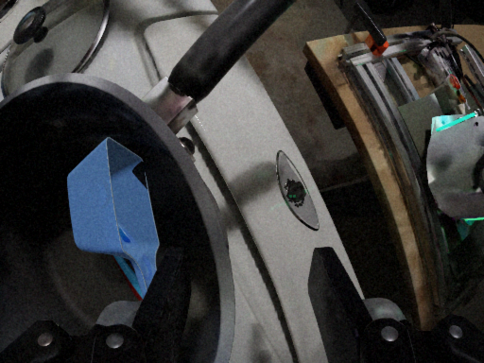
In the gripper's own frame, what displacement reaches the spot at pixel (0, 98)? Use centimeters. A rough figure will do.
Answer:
Left 35 centimeters, up 11 centimeters, forward 16 centimeters
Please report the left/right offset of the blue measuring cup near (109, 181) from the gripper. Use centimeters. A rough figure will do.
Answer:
Left 8 centimeters
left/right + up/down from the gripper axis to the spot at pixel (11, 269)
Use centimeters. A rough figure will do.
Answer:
Left 19 centimeters, down 5 centimeters
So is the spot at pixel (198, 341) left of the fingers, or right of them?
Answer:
Left
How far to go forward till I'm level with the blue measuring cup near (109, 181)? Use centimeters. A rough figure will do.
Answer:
Around 5 centimeters
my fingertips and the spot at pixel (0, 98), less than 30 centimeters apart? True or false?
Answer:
False
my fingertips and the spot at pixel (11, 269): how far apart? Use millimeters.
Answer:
Around 198 millimeters
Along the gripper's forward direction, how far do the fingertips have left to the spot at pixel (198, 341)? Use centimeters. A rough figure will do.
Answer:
Around 2 centimeters
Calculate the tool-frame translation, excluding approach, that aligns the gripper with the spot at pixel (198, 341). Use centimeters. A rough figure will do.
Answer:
Left 3 centimeters, down 9 centimeters
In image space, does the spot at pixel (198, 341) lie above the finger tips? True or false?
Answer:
False
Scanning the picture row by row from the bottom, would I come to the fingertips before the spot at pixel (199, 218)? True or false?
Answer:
True
